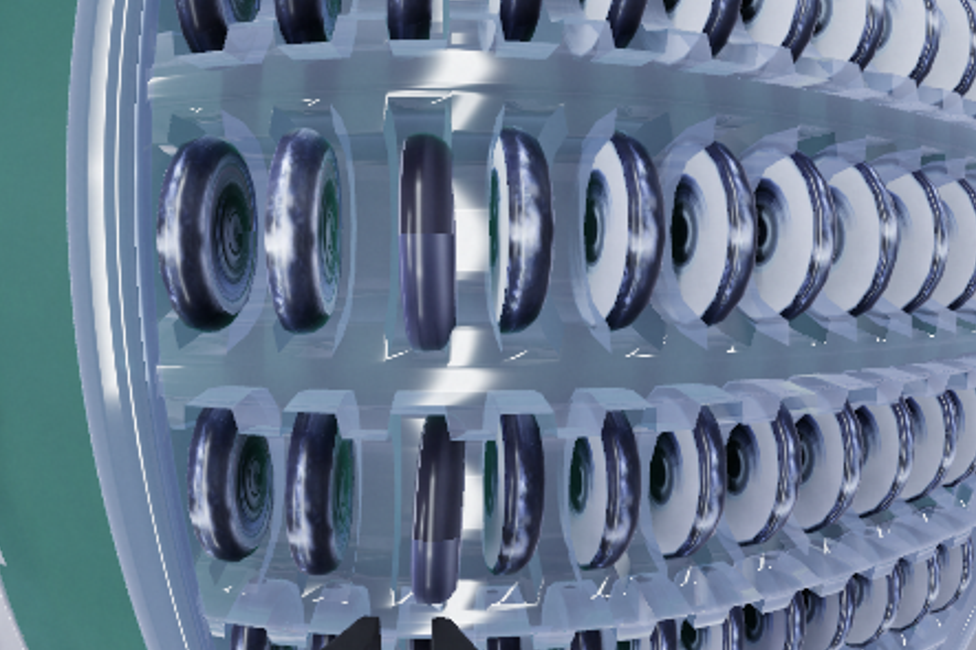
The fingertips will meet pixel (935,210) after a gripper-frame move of 116 mm to the right, 76 mm up and 11 mm forward.
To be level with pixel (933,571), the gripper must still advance 23 mm.
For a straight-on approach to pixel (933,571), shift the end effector 156 mm to the right and 28 mm down.
